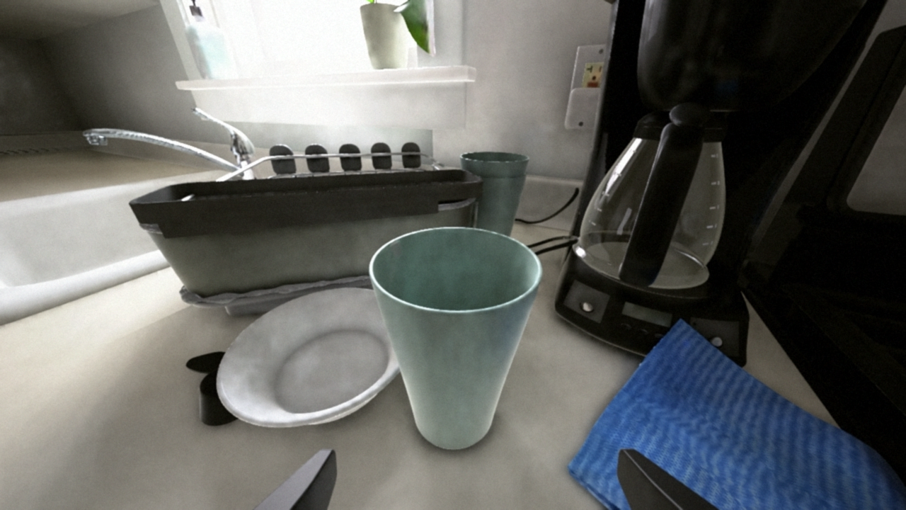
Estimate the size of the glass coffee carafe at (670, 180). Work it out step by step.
True size ≈ 13.6 cm
Edge pixels: (631, 283), (700, 103)
Size in pixels = √((700 − 631)² + (283 − 103)²) = 193 px
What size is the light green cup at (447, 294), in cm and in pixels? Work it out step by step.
True size ≈ 11.2 cm
Edge pixels: (410, 401), (471, 228)
Size in pixels = √((471 − 410)² + (401 − 228)²) = 183 px
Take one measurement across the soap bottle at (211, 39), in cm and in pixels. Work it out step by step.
True size ≈ 10.1 cm
Edge pixels: (189, 47), (225, 34)
Size in pixels = √((225 − 189)² + (47 − 34)²) = 38 px
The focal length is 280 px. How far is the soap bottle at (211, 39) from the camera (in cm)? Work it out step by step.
Distance = focal length × true size / size in pixels = 280 × 10.1 / 38 = 74.4 cm
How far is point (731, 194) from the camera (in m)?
0.300
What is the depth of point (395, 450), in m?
0.182
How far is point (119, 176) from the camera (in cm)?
89.7
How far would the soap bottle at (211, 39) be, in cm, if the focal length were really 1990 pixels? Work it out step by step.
Distance = focal length × true size / size in pixels = 1990 × 10.1 / 38 = 528.9 cm
